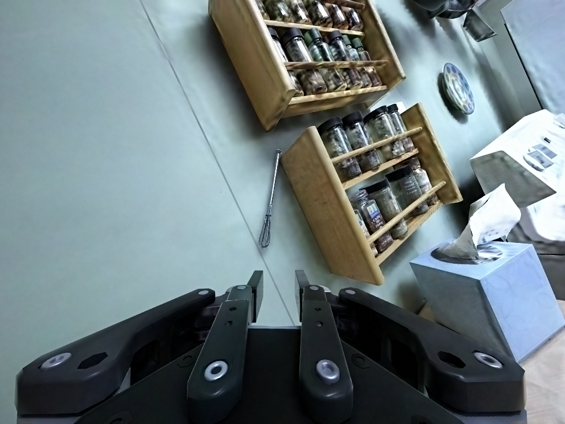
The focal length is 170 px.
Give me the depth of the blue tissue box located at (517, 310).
24.2 centimetres.
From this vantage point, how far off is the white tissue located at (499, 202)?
28.6 centimetres.
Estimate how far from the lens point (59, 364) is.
4.6 centimetres.
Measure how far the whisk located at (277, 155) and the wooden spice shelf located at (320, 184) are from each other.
10.4 centimetres.
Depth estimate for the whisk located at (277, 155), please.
30.0 centimetres.
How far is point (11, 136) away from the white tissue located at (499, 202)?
66.0 centimetres.
